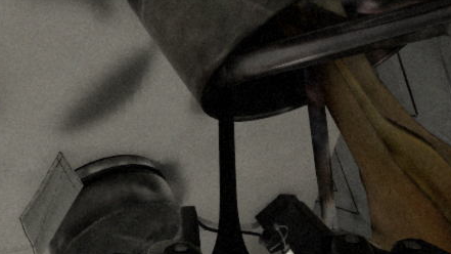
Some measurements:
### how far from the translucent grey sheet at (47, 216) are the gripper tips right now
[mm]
269 millimeters

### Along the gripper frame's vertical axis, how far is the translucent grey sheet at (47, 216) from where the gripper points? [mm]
Down by 80 millimeters

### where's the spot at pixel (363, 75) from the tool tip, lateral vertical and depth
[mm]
Right by 99 millimeters / up by 63 millimeters / forward by 90 millimeters

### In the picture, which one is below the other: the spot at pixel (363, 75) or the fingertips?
The fingertips

